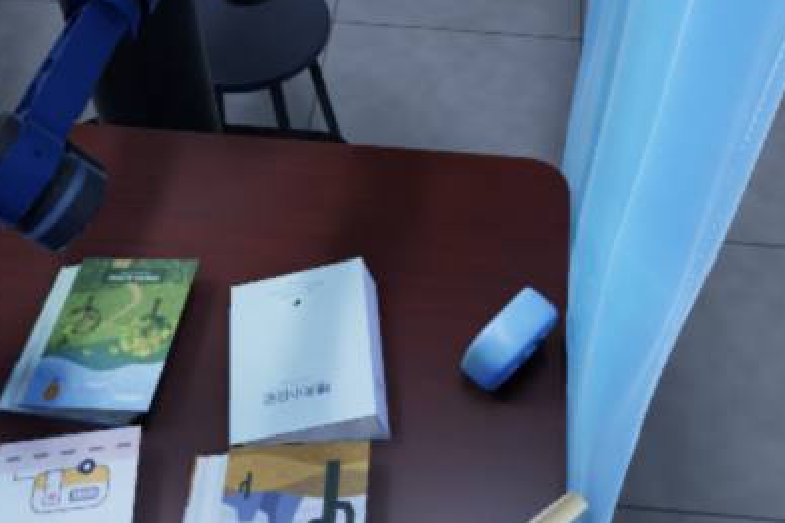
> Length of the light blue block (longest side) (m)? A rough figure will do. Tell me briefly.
I'd guess 0.10 meters.
